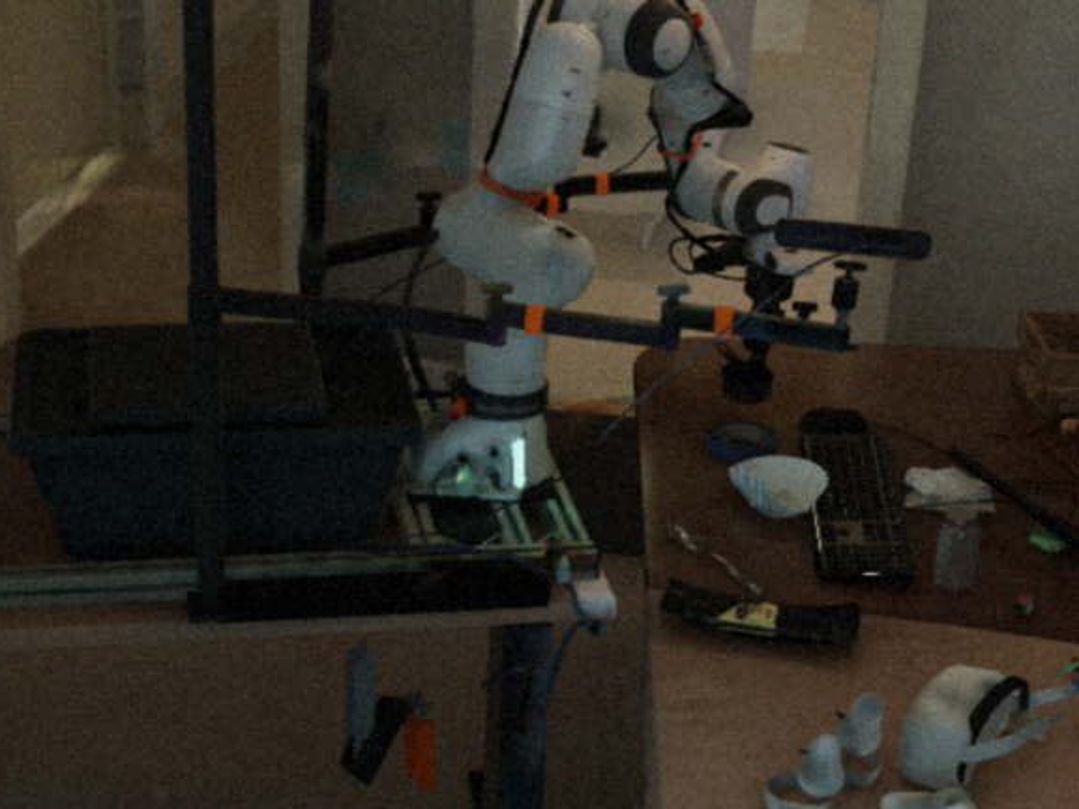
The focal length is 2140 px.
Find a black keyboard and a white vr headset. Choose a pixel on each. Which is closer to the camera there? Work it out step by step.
Black keyboard: at (843, 519), depth ~ 308.3 cm
White vr headset: at (931, 735), depth ~ 248.1 cm
Depths: 248.1 < 308.3
Answer: white vr headset
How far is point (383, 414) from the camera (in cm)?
282.4
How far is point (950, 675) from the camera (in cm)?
257.6
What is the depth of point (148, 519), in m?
2.79
